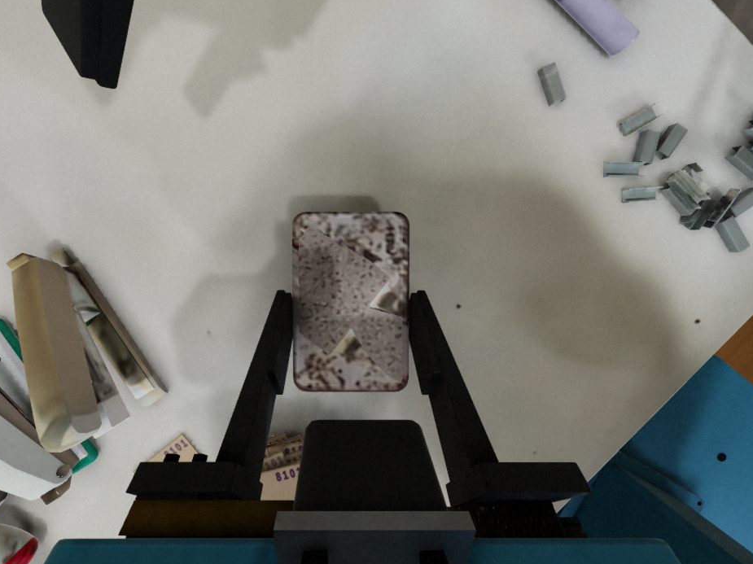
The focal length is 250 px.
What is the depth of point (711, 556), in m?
0.249
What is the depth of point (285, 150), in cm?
17.2
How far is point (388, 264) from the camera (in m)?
0.128
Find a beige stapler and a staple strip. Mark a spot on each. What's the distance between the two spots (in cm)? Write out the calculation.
Beige stapler: at (59, 376), depth ~ 12.8 cm
Staple strip: at (745, 166), depth ~ 17.3 cm
Difference across the image ~ 44.6 cm
Depth difference = 17.3 - 12.8 = 4.5 cm
Distance = sqrt(difference across the image**2 + depth difference**2) = sqrt(44.6**2 + 4.5**2) = 44.8 cm
